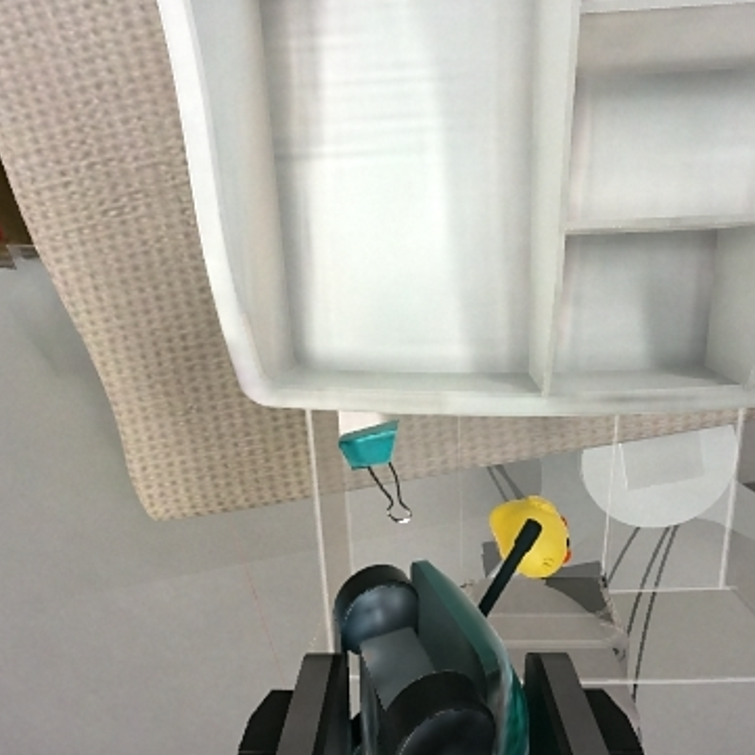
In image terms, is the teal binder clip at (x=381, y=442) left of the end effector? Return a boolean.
true

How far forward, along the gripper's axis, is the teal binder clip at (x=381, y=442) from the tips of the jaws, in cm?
14.4 cm

